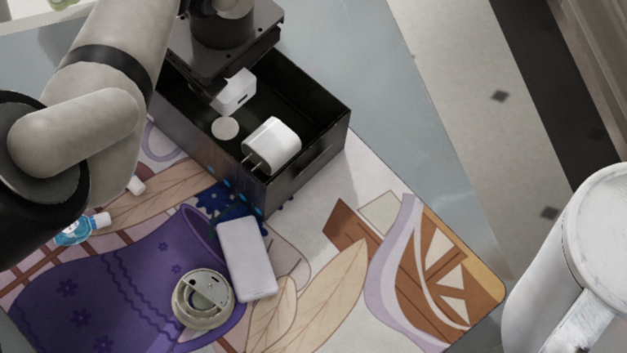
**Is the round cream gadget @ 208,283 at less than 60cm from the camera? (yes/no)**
No.

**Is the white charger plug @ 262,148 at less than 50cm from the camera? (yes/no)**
No.

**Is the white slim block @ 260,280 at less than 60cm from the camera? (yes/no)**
No.

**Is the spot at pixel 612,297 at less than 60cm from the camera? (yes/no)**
No.

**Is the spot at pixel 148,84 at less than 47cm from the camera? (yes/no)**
No.

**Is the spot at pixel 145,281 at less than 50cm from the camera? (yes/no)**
No.

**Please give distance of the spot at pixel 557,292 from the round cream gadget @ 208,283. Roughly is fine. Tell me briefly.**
Around 32cm, point to point.

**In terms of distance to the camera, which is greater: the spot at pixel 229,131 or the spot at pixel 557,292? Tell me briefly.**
The spot at pixel 229,131 is more distant.

